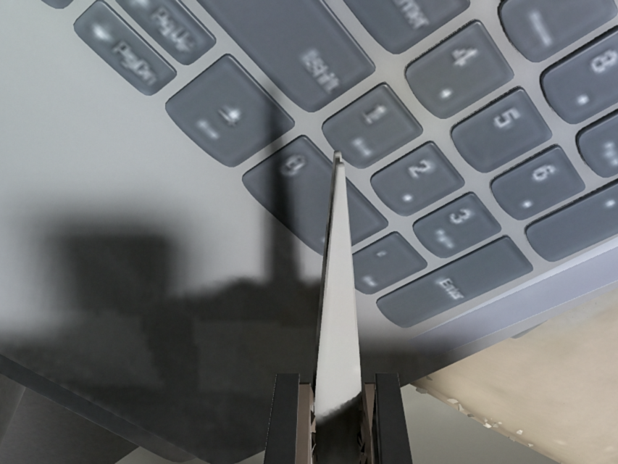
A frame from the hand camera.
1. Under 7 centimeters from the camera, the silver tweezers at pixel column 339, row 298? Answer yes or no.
no
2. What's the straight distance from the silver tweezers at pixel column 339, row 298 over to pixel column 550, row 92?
It comes to 53 millimeters.
